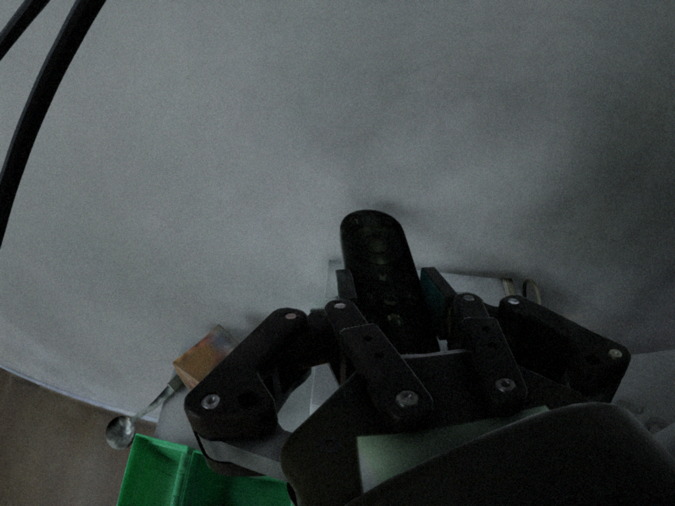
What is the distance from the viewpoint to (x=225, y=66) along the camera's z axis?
0.504 ft

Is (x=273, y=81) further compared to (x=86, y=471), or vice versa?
(x=86, y=471)

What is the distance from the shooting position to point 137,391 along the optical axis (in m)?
0.575

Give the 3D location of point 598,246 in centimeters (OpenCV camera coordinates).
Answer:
(24.5, -0.6, 24.4)

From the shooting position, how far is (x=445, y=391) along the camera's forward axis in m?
0.078

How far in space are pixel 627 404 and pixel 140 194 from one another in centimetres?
54.3

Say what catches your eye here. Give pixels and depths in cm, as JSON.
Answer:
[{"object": "metal spoon", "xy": [120, 425], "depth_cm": 23.3}]

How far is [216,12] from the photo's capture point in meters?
0.131

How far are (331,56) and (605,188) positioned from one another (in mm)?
225

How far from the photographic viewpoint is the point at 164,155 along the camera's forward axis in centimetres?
19.3

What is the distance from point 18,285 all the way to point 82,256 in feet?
0.688

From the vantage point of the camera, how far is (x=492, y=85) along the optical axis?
6.16 inches

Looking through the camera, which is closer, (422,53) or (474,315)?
(474,315)

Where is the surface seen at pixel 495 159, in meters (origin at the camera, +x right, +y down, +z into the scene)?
(0.102, -0.060, 0.192)

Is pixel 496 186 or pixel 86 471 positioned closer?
pixel 496 186

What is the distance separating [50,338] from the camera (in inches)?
17.18

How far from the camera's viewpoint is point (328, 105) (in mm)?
172

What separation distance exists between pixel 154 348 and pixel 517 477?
47.7 centimetres
